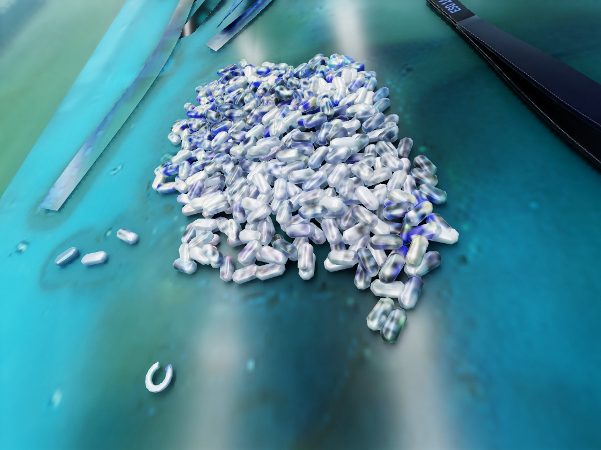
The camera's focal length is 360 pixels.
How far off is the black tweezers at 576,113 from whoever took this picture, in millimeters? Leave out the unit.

81

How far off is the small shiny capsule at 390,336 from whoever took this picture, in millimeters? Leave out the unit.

72

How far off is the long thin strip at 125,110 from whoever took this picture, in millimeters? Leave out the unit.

168

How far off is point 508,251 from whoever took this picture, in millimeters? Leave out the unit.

77

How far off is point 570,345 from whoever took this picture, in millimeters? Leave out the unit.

64

